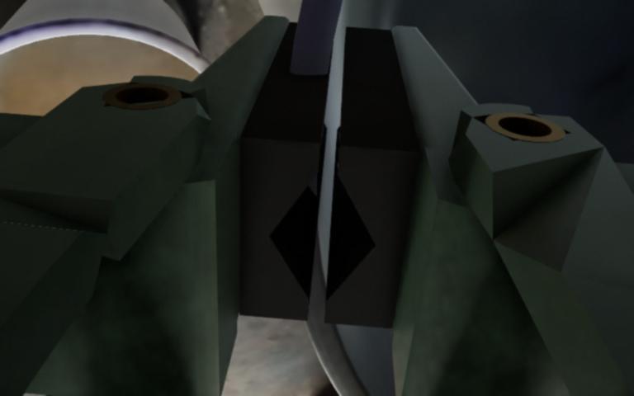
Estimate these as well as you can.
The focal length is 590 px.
Q1. What distance separates the surface at (18, 52) from the camera?
(A) 357 millimeters
(B) 640 millimeters
A1. B

Q2. What distance separates the surface at (79, 26) from the camera?
(A) 268 millimeters
(B) 513 millimeters
(C) 140 millimeters
A2. B

Q3. What distance separates the surface at (247, 64) from the camera?
(A) 72 millimeters
(B) 126 millimeters
A3. A

Q4. What distance separates the surface at (369, 95) from the camera?
(A) 68 millimeters
(B) 7 millimeters
(C) 14 millimeters
(D) 31 millimeters
A4. A

Q5. What distance separates the surface at (312, 314) from the camera?
(A) 12 millimeters
(B) 93 millimeters
(C) 47 millimeters
(D) 23 millimeters
A5. B

